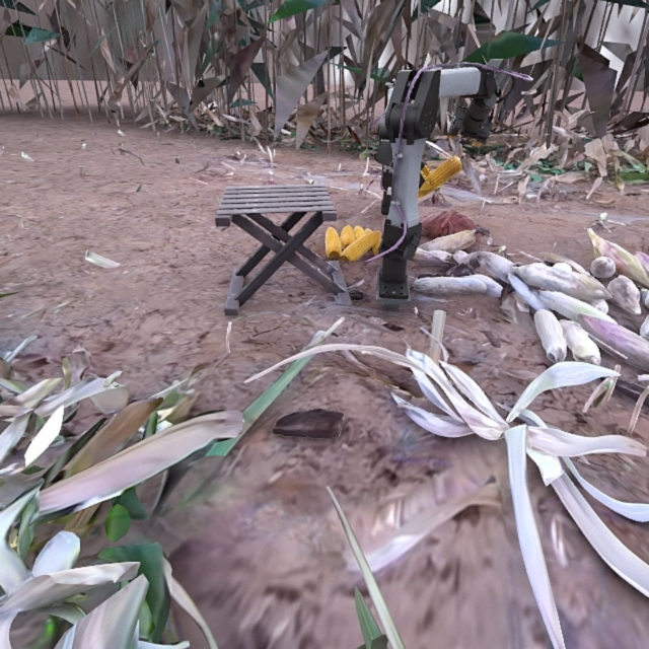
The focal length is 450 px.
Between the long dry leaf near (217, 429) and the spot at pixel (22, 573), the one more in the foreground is the spot at pixel (22, 573).
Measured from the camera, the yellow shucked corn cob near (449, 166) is 1.40 metres away.
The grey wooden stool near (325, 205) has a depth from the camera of 1.09 metres.
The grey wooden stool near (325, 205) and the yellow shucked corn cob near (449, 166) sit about 0.54 metres from each other.
